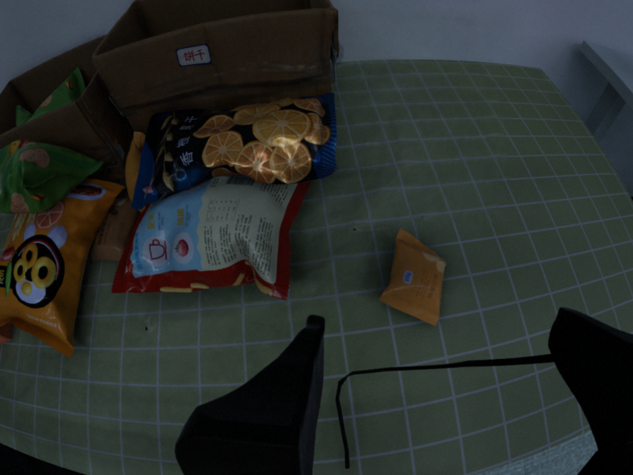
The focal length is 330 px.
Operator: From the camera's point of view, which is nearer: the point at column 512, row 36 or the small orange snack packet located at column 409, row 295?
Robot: the small orange snack packet located at column 409, row 295
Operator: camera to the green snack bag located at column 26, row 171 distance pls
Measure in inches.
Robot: 9.8 in
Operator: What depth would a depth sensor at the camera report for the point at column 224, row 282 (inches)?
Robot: 12.1 in
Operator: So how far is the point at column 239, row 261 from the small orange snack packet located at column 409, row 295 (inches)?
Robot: 6.3 in
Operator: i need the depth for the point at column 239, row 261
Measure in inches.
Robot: 11.9 in
